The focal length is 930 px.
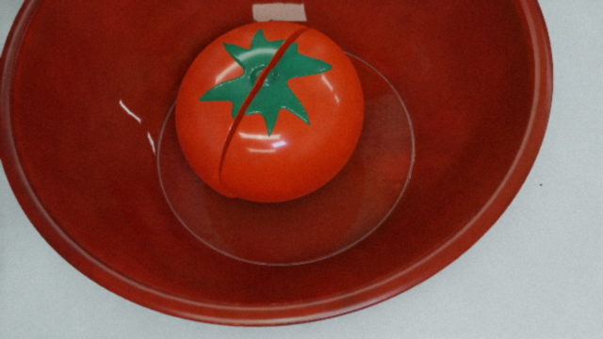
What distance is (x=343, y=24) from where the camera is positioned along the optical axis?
33.4cm

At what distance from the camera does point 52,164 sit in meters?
0.279

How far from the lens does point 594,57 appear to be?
13.02 inches

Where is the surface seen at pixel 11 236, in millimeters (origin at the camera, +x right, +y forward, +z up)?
(-98, 314, -23)

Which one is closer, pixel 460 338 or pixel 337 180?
pixel 460 338

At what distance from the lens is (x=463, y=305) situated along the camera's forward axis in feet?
0.953

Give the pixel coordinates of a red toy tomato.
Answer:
(319, 127)

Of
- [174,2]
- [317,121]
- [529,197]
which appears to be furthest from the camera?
[174,2]

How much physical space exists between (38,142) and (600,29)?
20.1 centimetres

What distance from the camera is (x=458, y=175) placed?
291 millimetres

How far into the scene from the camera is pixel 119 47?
1.046 feet

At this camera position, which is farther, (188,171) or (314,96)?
(188,171)

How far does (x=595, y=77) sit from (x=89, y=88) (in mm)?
175

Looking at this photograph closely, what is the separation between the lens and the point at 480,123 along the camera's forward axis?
0.292 metres

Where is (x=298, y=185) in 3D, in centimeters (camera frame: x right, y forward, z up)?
(-0.1, 27.8, -0.5)

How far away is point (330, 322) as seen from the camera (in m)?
0.291

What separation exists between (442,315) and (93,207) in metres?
0.113
